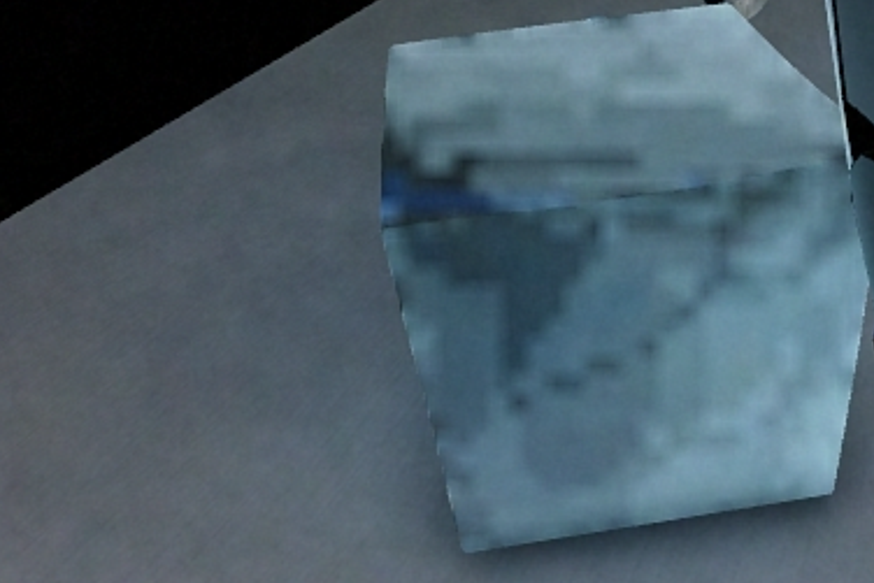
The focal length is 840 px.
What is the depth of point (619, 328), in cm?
10.5
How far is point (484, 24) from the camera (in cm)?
33.5
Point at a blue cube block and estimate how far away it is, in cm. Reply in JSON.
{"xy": [656, 314], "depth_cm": 10.5}
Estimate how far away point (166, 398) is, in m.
0.17
